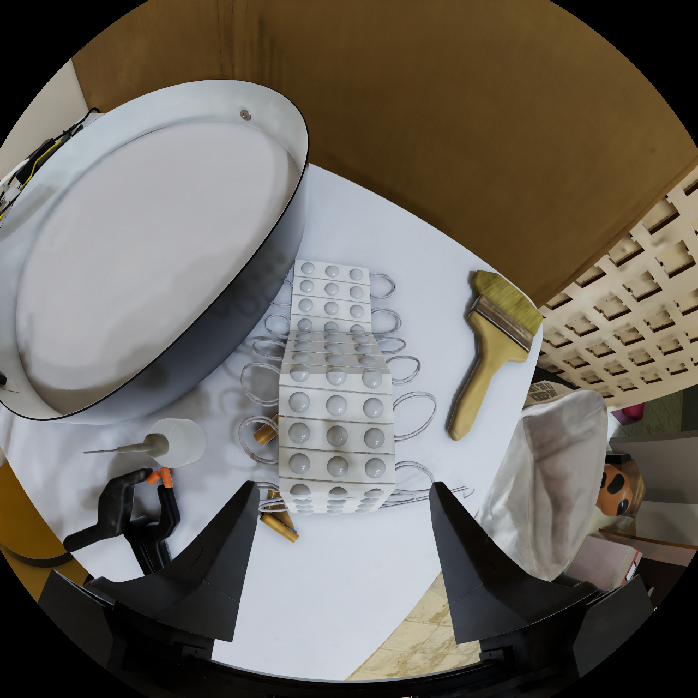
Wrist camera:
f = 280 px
Q1. Based on this photo, what's the distance between the large round shallow container located at (201, 173) and the point at (284, 182)?
A1. 126 mm.

Q2. Depth to the white domed sheet located at (323, 413), please.
A2. 179 mm.

Q3. I'd like the distance from the camera to the point at (100, 392).
A3. 207 mm.

Q4. How far is the black spring clamp located at (108, 527) from where the picture was taken?
A4. 144 mm.

Q5. Find the distance between the wooden paint brush located at (506, 310) and the camera.
A5. 283 mm.

Q6. I want to know how far the white glue bottle located at (175, 432) is from the camera.
A6. 178 mm.

Q7. Which of the point at (110, 502) or the large round shallow container located at (201, 173) is the shorter distance from the camera?
A7. The point at (110, 502).

